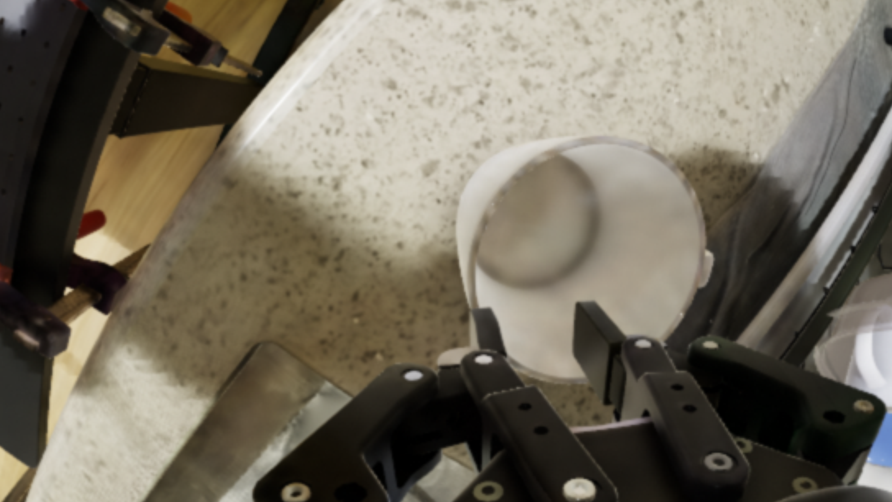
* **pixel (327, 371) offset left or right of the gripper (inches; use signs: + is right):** -4.0
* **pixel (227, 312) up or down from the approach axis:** down
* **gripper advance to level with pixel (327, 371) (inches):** 4.3
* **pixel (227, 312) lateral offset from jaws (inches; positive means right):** -6.3
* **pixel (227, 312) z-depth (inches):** 10.4
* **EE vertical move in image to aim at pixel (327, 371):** down
